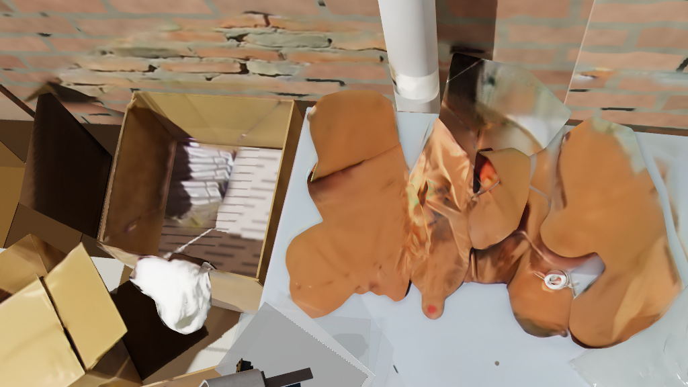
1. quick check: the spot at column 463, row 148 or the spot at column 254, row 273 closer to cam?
The spot at column 463, row 148
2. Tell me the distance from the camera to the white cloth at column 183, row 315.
143 centimetres
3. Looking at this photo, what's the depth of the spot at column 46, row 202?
169 centimetres
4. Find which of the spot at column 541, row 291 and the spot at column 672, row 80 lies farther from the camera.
The spot at column 672, row 80
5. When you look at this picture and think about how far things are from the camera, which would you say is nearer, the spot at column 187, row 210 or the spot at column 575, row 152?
The spot at column 575, row 152
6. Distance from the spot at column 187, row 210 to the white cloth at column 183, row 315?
44 centimetres
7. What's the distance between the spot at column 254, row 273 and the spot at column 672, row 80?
109 centimetres
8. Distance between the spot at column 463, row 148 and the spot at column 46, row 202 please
111 centimetres
